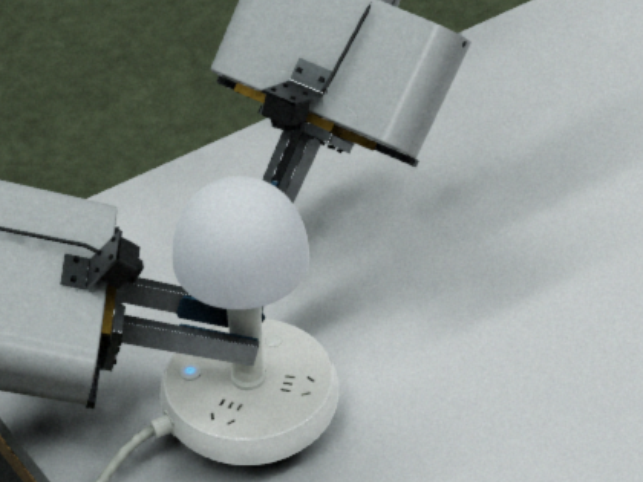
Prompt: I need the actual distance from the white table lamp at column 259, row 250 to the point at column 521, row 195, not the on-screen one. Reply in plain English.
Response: The segment joining the white table lamp at column 259, row 250 and the point at column 521, row 195 has a length of 1.2ft.

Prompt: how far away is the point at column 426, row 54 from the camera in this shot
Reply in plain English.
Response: The scene depth at the point at column 426, row 54 is 9.8ft.

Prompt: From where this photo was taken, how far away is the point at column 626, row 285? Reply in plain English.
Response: The picture puts the point at column 626, row 285 at a depth of 10.2ft.

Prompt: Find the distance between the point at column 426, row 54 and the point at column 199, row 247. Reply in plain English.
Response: As the crow flies, the point at column 426, row 54 to the point at column 199, row 247 is 0.8ft.

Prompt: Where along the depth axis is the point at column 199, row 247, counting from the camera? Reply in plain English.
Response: The camera is separated from the point at column 199, row 247 by 9.4ft.

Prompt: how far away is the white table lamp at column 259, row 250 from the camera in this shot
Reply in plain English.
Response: In camera coordinates, the white table lamp at column 259, row 250 has a depth of 9.4ft.

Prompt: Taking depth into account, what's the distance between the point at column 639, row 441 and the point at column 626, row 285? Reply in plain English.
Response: Measured point to point, the point at column 639, row 441 and the point at column 626, row 285 are 0.5ft apart.

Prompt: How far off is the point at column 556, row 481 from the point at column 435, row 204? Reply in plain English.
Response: The distance of the point at column 435, row 204 from the point at column 556, row 481 is about 0.9ft.

